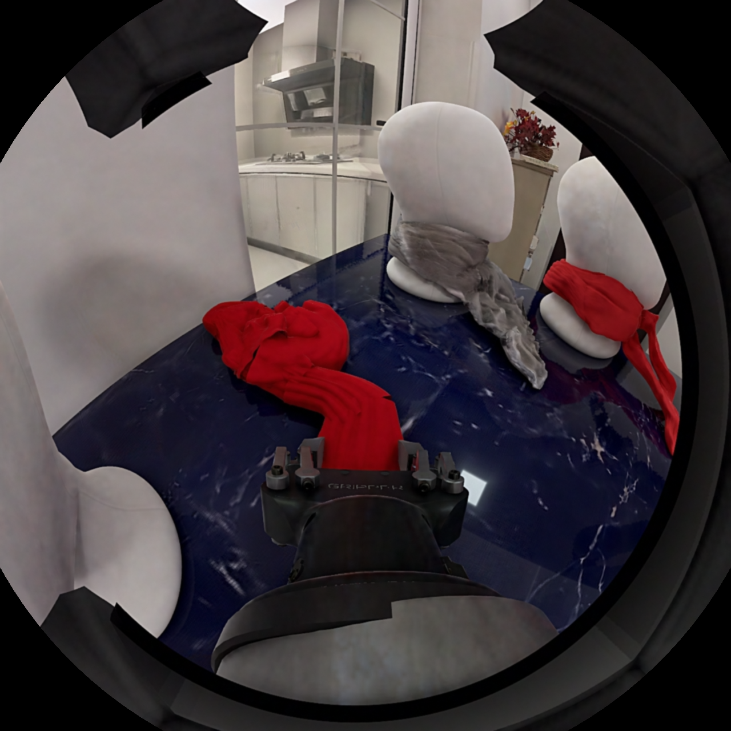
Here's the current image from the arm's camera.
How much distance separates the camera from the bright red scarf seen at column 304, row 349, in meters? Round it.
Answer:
About 0.27 m from the camera.
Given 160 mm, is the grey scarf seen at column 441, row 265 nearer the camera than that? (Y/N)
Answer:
N
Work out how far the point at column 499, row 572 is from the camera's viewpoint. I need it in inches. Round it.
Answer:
6 in from the camera.
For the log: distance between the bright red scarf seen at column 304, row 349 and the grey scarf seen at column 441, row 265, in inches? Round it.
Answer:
That's roughly 8 in.
